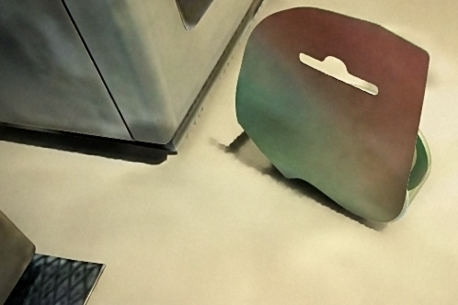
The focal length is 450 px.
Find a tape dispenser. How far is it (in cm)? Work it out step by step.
Pixel: (304, 106)
Opposite edges: (243, 53), (430, 153)
Size in the image = sqrt((430 - 243)^2 + (153 - 53)^2) = 212 px
Physical size: about 9.0 cm
Depth = focal length * physical size / size in the image = 450 * 9.0 / 212 = 19.1 cm
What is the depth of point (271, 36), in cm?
17.9
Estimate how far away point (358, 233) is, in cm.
21.6
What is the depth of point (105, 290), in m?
0.212
